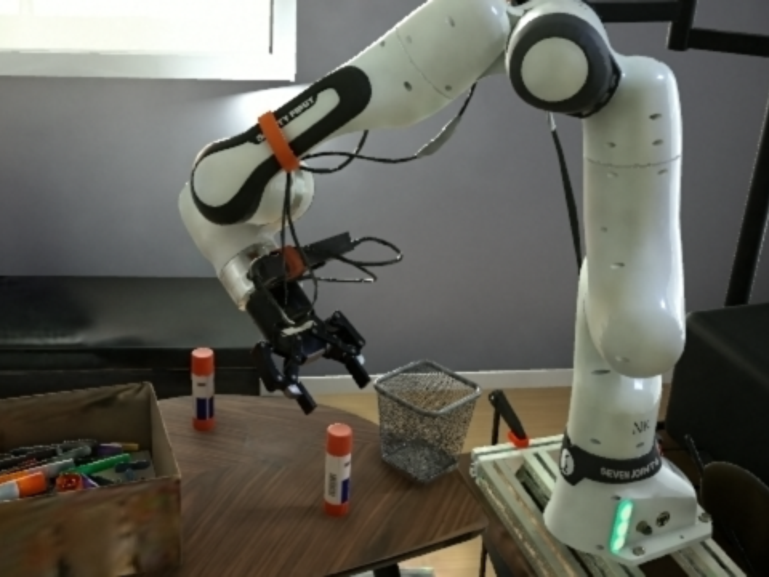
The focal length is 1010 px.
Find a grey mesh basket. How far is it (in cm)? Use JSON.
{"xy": [418, 462], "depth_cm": 116.5}
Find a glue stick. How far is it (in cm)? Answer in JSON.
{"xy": [207, 393], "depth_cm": 125.0}
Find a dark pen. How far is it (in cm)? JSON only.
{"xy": [8, 464], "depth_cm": 111.5}
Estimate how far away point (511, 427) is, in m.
1.633
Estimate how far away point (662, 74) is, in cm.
110.8
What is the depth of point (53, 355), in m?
2.697
